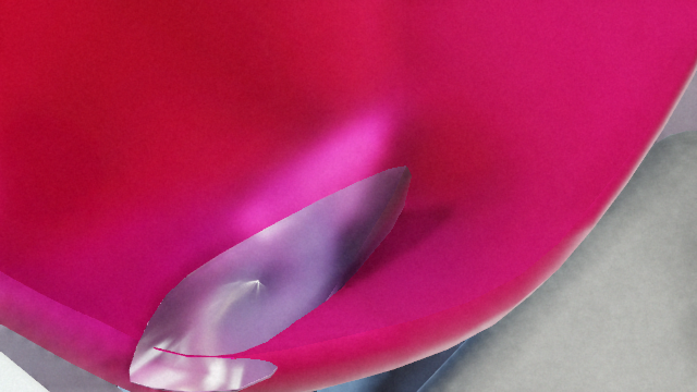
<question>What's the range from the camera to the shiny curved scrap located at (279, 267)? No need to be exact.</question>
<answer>63 centimeters</answer>
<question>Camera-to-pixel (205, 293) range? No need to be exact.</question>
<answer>63 centimeters</answer>
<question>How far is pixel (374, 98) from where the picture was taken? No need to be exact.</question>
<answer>70 centimeters</answer>
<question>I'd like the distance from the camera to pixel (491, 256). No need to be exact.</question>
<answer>66 centimeters</answer>
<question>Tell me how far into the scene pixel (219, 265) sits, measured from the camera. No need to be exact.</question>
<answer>63 centimeters</answer>
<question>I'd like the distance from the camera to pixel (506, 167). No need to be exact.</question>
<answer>68 centimeters</answer>
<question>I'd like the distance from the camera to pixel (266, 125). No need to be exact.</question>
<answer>69 centimeters</answer>
